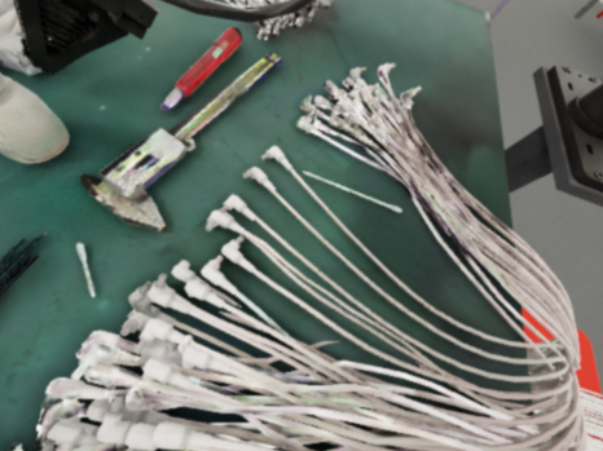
The range from the camera to the point at (223, 217) is 0.177 m.
The picture puts the small white bottle at (44, 137) at a depth of 0.158 m.
Depth-wise, of the point at (179, 299) and the white cable at (536, 376), the nearer is the point at (179, 299).
The Euclidean distance from the white cable at (536, 376) to the small white bottle at (44, 137) measures 0.400 m.
Out of the point at (515, 204) and the point at (588, 122), the one further from the camera is the point at (515, 204).
Between the point at (588, 122) and the point at (185, 96), the distance is 0.433 m.
The point at (541, 429) lies at roughly 0.186 m from the camera.
The Euclidean distance from the point at (515, 204) to the point at (282, 243) measures 1.597 m.
